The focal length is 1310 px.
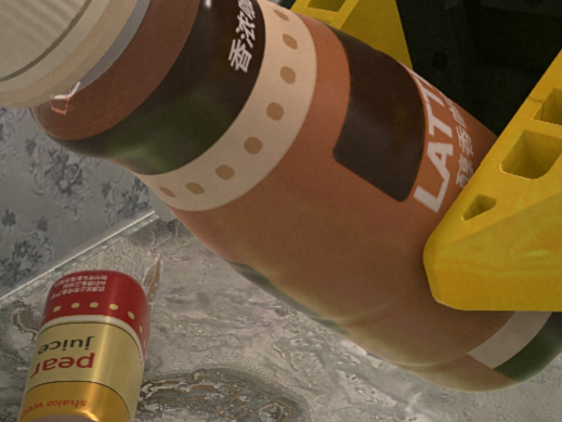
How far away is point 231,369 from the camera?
829 mm

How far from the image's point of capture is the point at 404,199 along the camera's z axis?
9.66 inches

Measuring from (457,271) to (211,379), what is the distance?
0.584 metres

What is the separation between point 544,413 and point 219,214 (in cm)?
57.9

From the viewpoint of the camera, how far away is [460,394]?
2.616 feet

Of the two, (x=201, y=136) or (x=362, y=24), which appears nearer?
(x=201, y=136)

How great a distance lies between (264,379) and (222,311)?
0.247 feet

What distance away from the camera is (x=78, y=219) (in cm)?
101.3

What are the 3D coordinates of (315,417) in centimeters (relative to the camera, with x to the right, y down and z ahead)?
(2.1, 12.5, 78.9)

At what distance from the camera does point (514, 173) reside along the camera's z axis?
257 millimetres

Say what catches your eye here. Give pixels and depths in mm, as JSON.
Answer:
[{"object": "plastic bottle", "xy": [72, 405], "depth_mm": 718}]

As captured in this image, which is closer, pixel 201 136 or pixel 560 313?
pixel 201 136

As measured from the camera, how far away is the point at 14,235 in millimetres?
973

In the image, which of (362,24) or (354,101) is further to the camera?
(362,24)

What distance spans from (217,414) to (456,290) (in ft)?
1.828

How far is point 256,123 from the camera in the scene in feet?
0.741

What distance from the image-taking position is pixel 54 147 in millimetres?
969

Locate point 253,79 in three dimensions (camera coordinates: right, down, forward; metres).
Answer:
(-0.005, -0.022, 0.224)
